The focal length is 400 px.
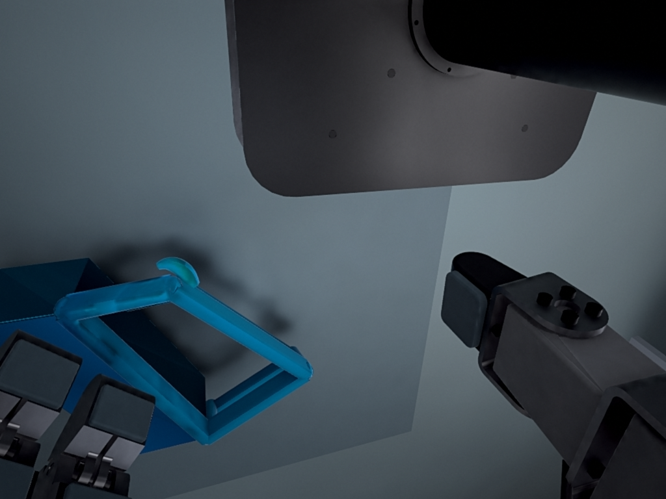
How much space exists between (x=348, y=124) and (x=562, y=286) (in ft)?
1.821

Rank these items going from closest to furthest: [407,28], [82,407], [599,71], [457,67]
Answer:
[82,407]
[599,71]
[407,28]
[457,67]

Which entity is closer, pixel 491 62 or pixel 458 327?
pixel 458 327

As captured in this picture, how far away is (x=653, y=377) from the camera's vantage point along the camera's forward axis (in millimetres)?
84

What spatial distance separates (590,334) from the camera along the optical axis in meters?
0.100

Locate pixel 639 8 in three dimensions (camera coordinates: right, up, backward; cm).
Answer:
(21.9, 17.3, -28.9)

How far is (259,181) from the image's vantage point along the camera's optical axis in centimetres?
63.1

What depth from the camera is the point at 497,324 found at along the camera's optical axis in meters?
0.126

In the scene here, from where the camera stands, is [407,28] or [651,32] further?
[407,28]

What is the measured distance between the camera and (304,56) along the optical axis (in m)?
0.561

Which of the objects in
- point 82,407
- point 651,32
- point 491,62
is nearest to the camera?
point 82,407

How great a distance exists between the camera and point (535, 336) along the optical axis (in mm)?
106

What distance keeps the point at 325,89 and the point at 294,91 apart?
0.045 metres

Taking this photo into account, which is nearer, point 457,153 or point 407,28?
point 407,28

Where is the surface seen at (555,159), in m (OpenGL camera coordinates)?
(0.428, 0.173, -0.778)

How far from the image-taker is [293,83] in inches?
22.61

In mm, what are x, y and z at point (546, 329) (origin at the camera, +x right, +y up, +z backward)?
(55, -21, -105)

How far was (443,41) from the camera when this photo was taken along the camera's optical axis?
548 mm

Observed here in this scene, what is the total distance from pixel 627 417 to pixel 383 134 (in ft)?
1.992

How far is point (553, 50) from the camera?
1.238ft

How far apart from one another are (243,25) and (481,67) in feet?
1.036

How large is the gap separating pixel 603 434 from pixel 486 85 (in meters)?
0.675

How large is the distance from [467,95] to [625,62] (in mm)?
359
